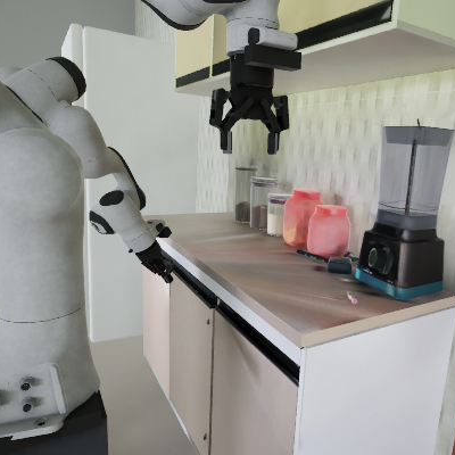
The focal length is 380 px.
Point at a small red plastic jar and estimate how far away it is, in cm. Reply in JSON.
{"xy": [332, 241], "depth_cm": 119.5}
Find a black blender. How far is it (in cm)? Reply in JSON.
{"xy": [381, 261], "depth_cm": 91.8}
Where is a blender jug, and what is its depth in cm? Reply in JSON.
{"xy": [412, 170], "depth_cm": 83.2}
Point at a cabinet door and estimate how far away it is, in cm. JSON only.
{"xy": [154, 330], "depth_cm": 168.9}
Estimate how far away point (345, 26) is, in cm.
78.9
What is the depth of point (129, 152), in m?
2.121
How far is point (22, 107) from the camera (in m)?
0.511
